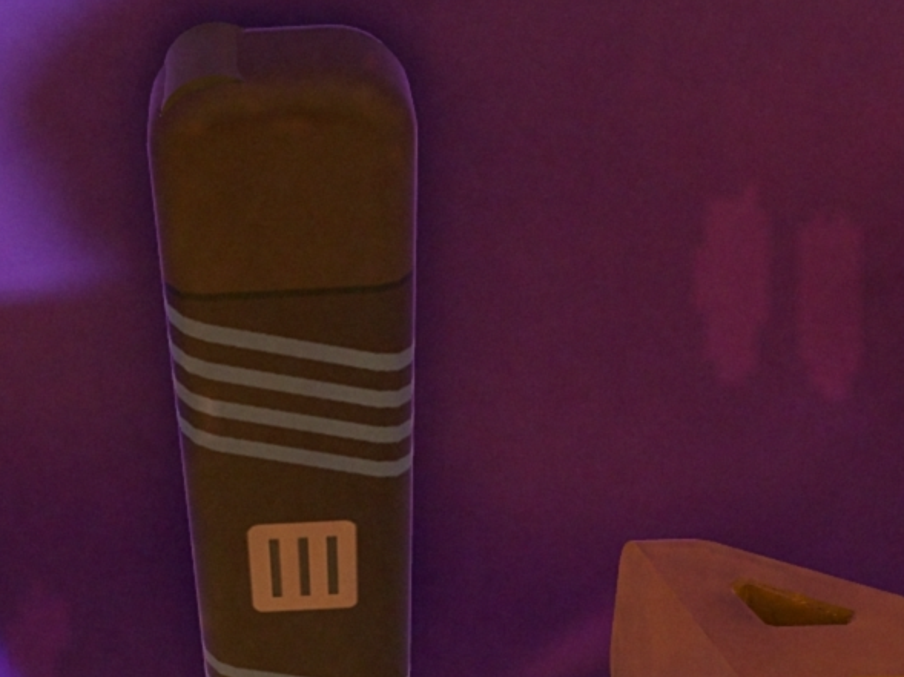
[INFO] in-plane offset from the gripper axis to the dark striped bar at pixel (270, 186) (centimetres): 0.2 to the left and 1.9 up
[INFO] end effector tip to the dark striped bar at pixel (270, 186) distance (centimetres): 3.2
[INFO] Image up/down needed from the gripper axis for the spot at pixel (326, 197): up
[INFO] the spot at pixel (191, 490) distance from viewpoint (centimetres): 13.0
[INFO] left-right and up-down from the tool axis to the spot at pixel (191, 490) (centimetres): 0.9 to the left and 1.5 down
